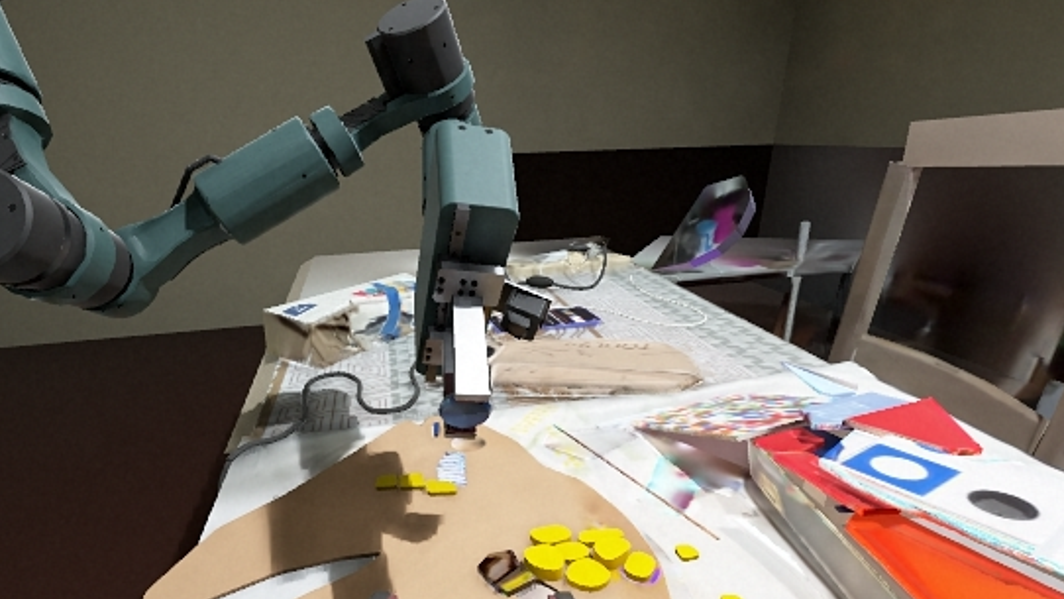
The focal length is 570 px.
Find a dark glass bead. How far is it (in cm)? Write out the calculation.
Pixel: (472, 411)
Opposite edges: (439, 406), (488, 417)
Apparent size = √((488 - 439)² + (417 - 406)²) = 50 px
Actual size ≈ 2.8 cm
Depth = focal length × actual size / apparent size = 570 × 2.8 / 50 = 31.9 cm
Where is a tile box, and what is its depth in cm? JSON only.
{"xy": [835, 556], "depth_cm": 36.7}
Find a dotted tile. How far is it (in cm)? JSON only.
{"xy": [896, 462], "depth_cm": 37.4}
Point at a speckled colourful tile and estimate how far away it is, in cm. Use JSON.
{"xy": [723, 421], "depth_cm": 50.1}
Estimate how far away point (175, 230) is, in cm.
41.7
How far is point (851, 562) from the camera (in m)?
0.350
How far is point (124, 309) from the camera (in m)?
0.416
